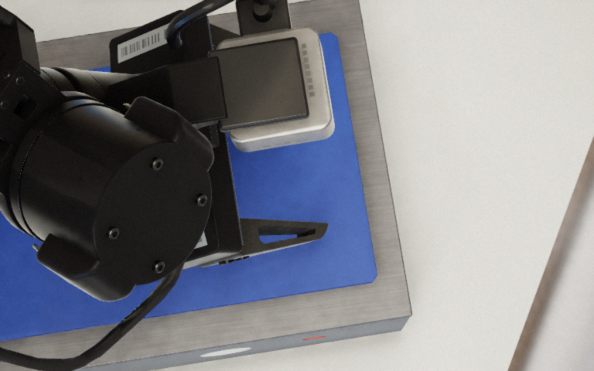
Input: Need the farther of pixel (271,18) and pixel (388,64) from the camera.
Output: Pixel (388,64).
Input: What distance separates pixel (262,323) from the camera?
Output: About 37.6 in.
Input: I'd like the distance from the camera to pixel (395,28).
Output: About 41.7 in.
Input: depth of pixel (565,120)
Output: About 41.4 in.
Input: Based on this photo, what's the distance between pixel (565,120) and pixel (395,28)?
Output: About 4.1 in.
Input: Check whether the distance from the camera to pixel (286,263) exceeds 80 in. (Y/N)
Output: N.
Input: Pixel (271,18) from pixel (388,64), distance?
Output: About 10.6 in.
